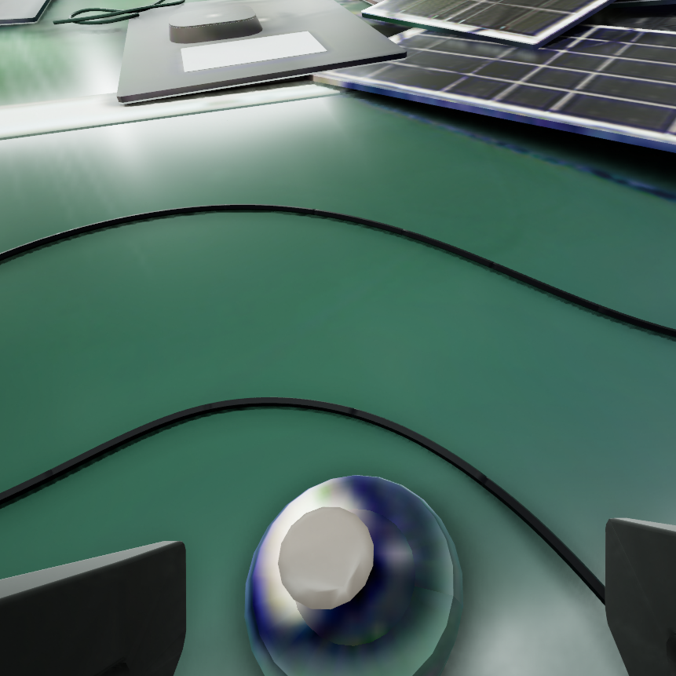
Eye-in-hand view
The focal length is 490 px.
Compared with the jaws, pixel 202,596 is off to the left.
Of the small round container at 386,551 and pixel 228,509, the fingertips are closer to the small round container at 386,551.
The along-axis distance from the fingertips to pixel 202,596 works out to three centimetres.
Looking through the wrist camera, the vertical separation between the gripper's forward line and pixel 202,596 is two centimetres down.
